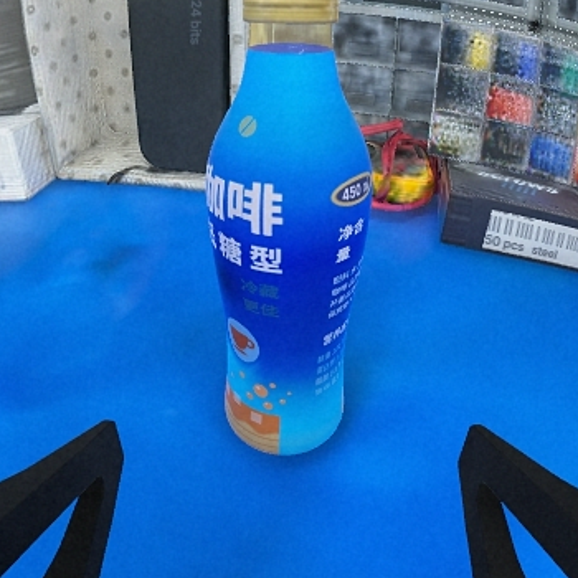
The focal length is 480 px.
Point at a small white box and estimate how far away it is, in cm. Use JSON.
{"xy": [17, 172], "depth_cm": 45.6}
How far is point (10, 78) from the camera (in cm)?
48.4
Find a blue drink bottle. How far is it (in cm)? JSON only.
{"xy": [278, 364], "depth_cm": 19.0}
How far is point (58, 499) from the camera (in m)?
0.084
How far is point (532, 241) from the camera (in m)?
0.360
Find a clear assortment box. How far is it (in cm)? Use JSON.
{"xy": [529, 91], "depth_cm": 34.2}
